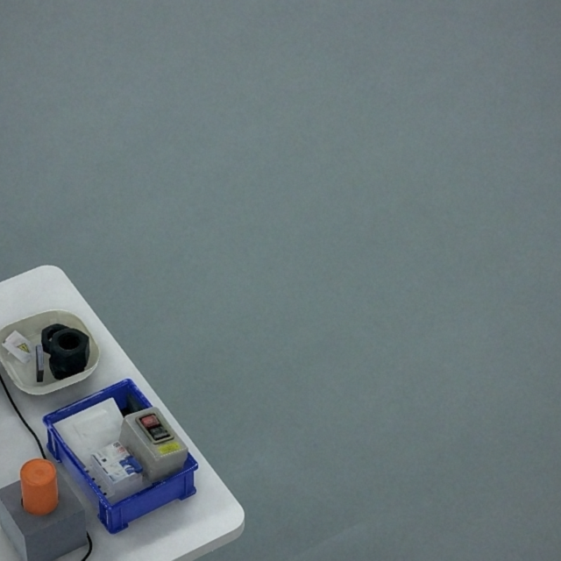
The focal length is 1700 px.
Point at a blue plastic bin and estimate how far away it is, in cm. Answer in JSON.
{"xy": [138, 505], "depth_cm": 235.2}
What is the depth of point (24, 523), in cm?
226.5
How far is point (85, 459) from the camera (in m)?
2.39
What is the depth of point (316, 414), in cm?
349.6
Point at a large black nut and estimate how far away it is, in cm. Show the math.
Position in the image: (73, 347)
Edge pixels: (68, 328), (71, 371)
Size in pixels = √((71 - 68)² + (371 - 328)²) = 43 px
Actual size ≈ 6.5 cm
Distance from the camera = focal length · actual size / size in pixels = 1700 · 6.5 / 43 = 257.0 cm
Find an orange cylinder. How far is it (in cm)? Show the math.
Position in the image: (39, 476)
Edge pixels: (36, 458), (42, 514)
Size in pixels = √((42 - 36)² + (514 - 458)²) = 56 px
Actual size ≈ 7.7 cm
Distance from the camera = focal length · actual size / size in pixels = 1700 · 7.7 / 56 = 233.8 cm
